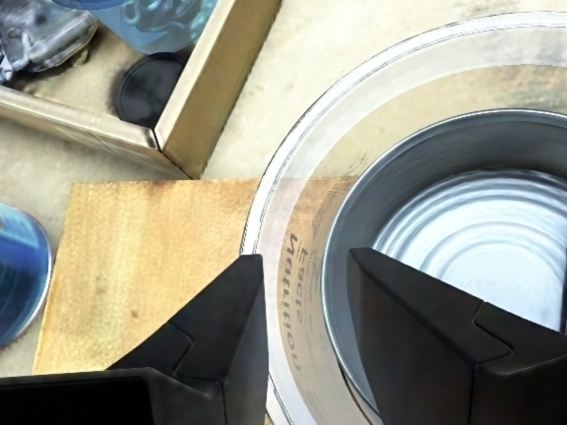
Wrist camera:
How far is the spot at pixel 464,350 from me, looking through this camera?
Its depth is about 62 millimeters.
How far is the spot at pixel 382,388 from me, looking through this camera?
Its depth is about 90 millimeters.
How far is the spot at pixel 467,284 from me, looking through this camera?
Its depth is about 169 millimeters.
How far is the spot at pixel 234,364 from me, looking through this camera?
Its depth is about 65 millimeters.
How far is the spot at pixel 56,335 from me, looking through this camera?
Its depth is about 219 millimeters.
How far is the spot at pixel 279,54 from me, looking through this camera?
Its depth is about 253 millimeters.
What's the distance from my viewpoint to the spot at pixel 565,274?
It's about 161 millimeters away.
